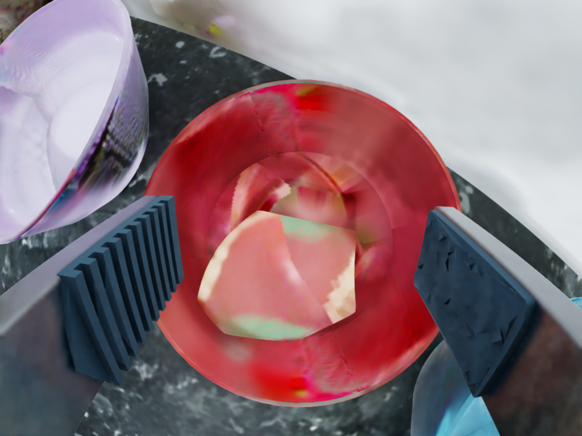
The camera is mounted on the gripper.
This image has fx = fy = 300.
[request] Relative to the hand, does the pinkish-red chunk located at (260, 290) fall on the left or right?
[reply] left
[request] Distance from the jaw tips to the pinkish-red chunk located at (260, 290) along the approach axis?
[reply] approx. 14 millimetres
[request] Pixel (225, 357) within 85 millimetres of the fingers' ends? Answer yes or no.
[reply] yes
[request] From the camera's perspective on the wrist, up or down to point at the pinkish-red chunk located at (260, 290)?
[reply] down
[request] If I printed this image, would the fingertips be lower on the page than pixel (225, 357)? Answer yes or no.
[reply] no
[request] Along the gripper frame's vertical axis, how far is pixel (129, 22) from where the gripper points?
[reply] up: 69 millimetres
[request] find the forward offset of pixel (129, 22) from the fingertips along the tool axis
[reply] approx. 27 millimetres
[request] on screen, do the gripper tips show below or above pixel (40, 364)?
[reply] above
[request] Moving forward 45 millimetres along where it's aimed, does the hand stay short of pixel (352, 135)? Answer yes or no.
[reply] yes
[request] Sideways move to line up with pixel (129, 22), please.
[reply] left: 59 millimetres
